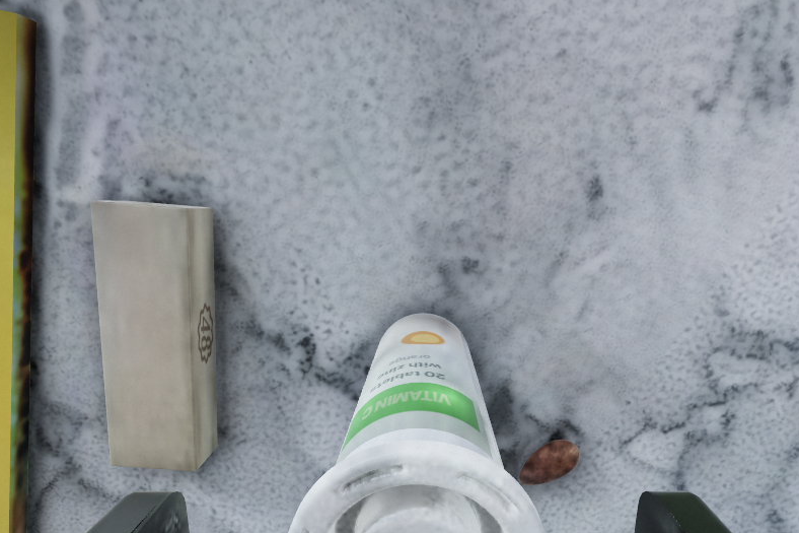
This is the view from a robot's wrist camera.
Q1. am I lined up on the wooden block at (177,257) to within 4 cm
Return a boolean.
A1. false

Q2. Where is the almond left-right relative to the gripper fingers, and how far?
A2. 4.0 cm right

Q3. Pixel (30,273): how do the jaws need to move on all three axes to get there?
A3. 11.4 cm left, 2.7 cm up and 7.2 cm forward

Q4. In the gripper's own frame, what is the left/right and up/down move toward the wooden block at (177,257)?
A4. 6.3 cm left and 3.4 cm up

